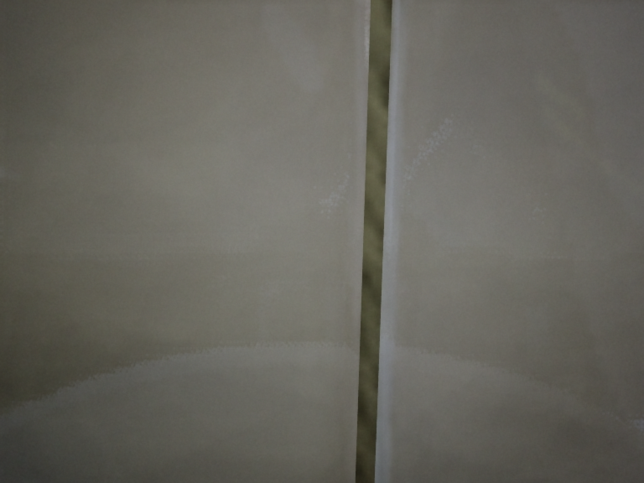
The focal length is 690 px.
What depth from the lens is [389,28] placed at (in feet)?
0.25

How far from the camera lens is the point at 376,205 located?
0.08 m

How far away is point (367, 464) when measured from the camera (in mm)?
83

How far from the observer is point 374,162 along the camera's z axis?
3.04 inches

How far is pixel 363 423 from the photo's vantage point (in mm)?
82

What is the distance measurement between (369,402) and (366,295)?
13 millimetres

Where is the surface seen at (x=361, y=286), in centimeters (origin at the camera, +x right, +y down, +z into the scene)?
(0.5, 0.5, 8.0)

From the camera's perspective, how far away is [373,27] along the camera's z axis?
0.246ft

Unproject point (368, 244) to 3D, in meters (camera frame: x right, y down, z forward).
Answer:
(0.005, 0.000, 0.079)

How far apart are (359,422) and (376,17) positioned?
0.152 ft

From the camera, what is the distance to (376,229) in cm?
7.8

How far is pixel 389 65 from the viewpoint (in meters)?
0.08

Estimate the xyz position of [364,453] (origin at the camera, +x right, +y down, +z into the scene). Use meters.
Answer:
(0.005, 0.025, 0.083)

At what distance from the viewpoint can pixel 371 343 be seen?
8.1cm
